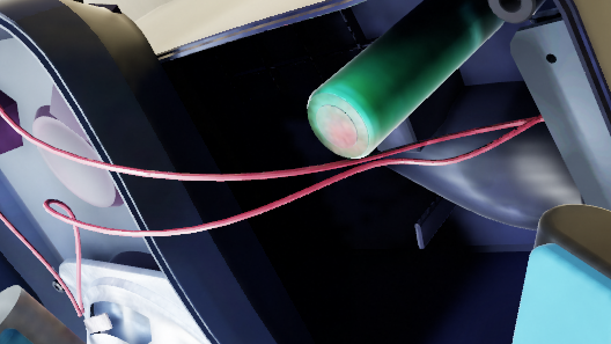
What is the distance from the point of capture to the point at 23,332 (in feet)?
0.448

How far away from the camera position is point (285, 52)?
0.318m

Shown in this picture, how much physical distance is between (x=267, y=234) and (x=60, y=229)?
0.338 ft

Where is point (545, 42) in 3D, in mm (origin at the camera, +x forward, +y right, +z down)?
(188, 55, -30)

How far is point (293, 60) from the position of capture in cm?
31.5

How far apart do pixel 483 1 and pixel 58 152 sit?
0.116 m

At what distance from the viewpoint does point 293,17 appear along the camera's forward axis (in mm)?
180

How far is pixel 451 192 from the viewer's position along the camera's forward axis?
267 mm

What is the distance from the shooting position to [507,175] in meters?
0.246

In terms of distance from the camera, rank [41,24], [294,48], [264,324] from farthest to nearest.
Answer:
1. [294,48]
2. [264,324]
3. [41,24]

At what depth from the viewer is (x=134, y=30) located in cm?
21.4

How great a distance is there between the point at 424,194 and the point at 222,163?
0.104 metres

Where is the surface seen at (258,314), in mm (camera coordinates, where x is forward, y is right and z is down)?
(236, -13, 41)

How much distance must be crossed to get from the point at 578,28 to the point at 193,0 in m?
0.183

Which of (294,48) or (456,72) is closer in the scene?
(456,72)

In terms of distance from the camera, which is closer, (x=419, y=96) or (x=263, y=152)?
(x=419, y=96)

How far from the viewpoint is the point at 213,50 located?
0.337 metres

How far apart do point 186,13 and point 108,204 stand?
0.070m

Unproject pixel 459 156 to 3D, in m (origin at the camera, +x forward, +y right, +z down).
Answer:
(0.215, 0.041, -0.004)

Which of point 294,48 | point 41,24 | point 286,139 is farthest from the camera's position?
point 286,139

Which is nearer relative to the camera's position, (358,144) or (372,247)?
(358,144)

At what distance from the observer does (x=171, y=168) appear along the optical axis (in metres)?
0.213

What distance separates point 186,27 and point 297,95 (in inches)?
3.43
